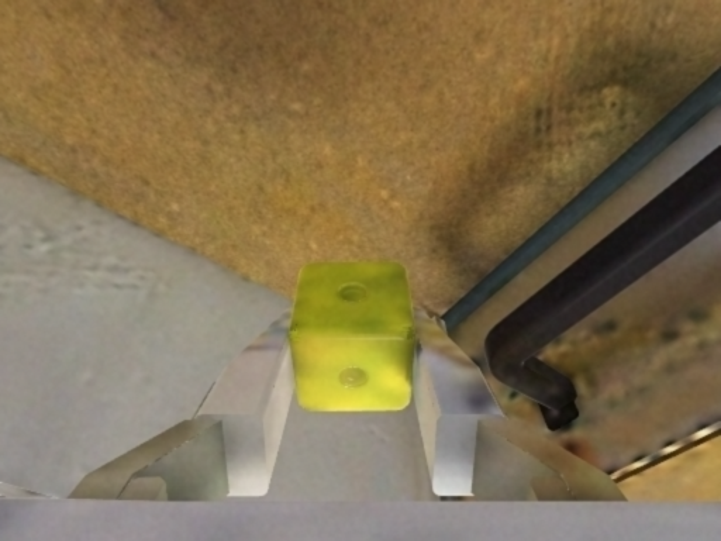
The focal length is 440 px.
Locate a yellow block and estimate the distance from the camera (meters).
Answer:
(331, 361), 0.124 meters

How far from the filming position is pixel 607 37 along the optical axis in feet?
1.020

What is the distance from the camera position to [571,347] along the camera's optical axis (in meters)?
0.337

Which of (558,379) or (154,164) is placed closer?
(558,379)

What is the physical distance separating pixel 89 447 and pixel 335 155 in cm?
26.5

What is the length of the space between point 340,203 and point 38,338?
0.241 m

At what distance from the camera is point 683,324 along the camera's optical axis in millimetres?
276

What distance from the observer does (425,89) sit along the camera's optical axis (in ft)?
1.089

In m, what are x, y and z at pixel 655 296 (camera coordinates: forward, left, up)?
(0.300, -0.201, -0.018)

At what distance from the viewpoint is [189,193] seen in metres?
0.384

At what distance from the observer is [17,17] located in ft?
0.995

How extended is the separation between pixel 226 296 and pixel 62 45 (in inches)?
8.84

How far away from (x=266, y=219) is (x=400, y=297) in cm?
29.2

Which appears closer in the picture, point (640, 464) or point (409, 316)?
point (409, 316)

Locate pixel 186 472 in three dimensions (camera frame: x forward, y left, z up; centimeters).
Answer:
(8.2, 3.2, -3.8)

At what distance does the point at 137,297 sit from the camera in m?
0.348

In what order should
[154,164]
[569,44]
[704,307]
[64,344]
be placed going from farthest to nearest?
[154,164]
[569,44]
[64,344]
[704,307]

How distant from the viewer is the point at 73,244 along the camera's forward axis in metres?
0.346
